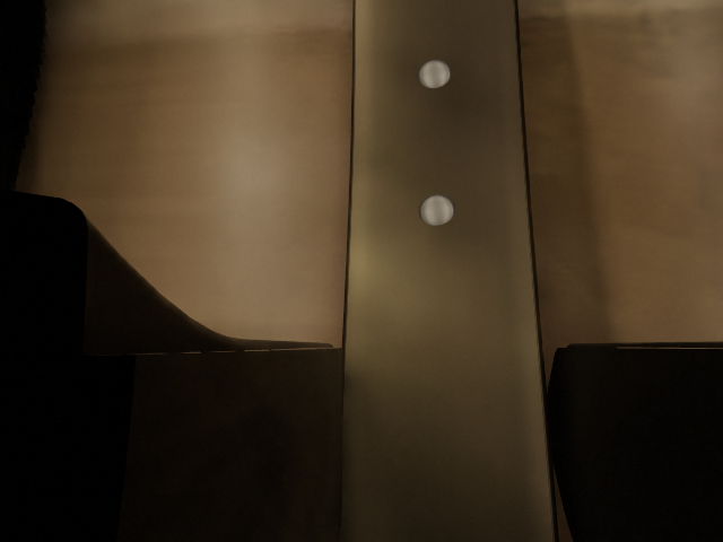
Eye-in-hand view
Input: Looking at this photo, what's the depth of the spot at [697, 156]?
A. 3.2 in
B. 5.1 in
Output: B. 5.1 in
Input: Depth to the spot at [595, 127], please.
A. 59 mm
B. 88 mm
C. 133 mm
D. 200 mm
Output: C. 133 mm
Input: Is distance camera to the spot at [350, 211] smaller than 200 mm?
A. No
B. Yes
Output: B. Yes
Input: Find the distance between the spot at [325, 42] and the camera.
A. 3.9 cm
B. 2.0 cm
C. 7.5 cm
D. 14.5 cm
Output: D. 14.5 cm
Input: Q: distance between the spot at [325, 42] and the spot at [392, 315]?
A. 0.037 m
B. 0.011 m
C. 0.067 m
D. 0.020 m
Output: C. 0.067 m
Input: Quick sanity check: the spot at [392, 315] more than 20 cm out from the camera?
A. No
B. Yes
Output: A. No
